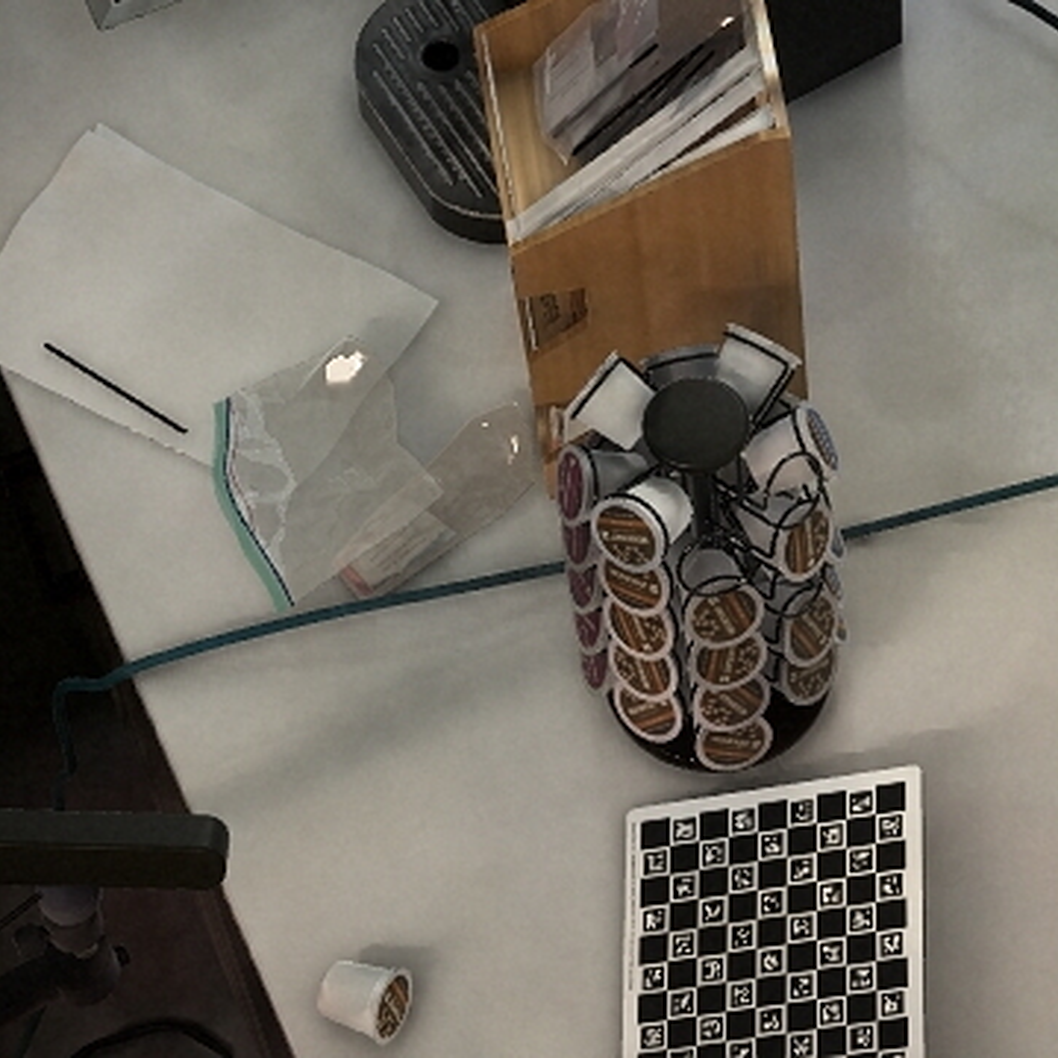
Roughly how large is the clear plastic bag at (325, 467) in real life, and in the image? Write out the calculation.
True size ≈ 12.5 cm
Edge pixels: (226, 519), (396, 432)
Apparent size = √((396 - 226)² + (519 - 432)²) = 191 px
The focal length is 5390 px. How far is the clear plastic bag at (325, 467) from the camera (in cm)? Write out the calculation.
Distance = focal length · true size / apparent size = 5390 · 12.5 / 191 = 352.7 cm
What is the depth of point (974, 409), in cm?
358.0
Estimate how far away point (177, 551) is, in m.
3.561
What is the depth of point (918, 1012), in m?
3.311
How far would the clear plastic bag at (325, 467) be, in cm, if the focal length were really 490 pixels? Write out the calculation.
Distance = focal length · true size / apparent size = 490 · 12.5 / 191 = 32.1 cm
